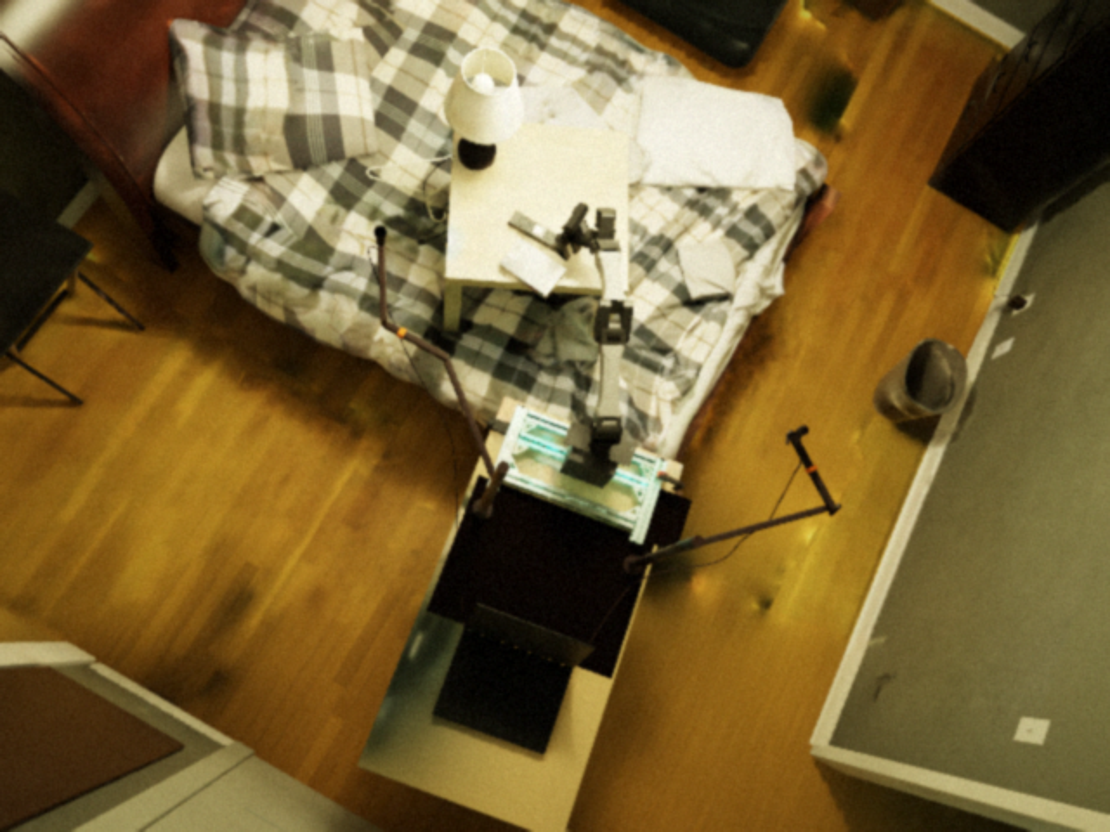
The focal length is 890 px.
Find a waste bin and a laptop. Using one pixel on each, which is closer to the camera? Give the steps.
Waste bin: at (894, 392), depth ≈ 369.1 cm
Laptop: at (515, 694), depth ≈ 255.1 cm
Compare the depths: 255.1 < 369.1
Answer: laptop
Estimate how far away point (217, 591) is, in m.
3.323
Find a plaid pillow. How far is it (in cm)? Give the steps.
Pixel: (276, 120)
Opposite edges: (180, 101), (367, 77)
Span in pixels = √((367 - 180)² + (101 - 77)²) = 189 px
Actual span ≈ 61.5 cm
Depth = focal length × actual span / span in pixels = 890 × 61.5 / 189 = 289.6 cm
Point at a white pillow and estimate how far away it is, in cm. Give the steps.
Pixel: (711, 153)
Opposite edges: (636, 131), (793, 135)
Span in pixels = √((793 - 636)² + (135 - 131)²) = 157 px
Actual span ≈ 59.4 cm
Depth = focal length × actual span / span in pixels = 890 × 59.4 / 157 = 336.7 cm
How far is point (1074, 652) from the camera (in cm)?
242.2
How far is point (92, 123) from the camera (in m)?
2.725
